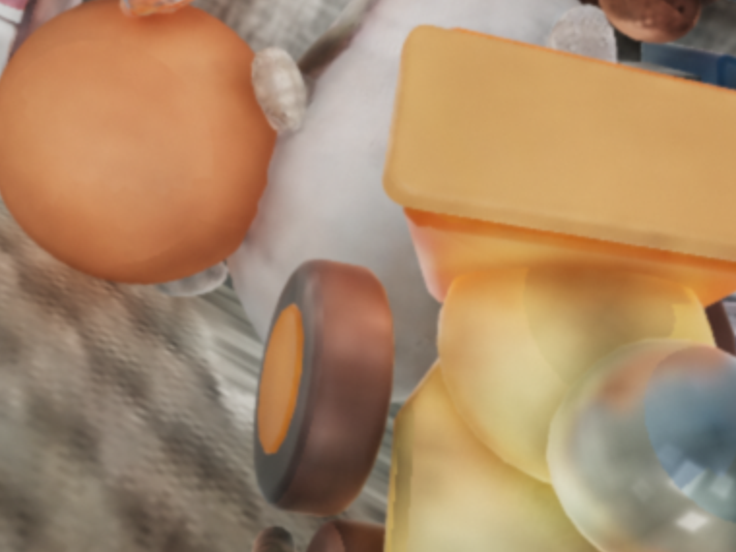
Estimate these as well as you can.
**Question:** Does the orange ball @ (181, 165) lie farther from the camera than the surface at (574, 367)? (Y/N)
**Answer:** Y

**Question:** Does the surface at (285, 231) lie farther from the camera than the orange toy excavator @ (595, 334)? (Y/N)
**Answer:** Y

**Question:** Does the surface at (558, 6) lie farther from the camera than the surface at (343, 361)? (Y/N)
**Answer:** Y

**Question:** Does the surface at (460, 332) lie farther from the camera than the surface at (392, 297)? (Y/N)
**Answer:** N

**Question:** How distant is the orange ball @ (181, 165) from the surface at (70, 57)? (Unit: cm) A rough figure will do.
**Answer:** 4

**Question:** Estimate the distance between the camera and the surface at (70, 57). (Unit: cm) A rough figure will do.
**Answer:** 22

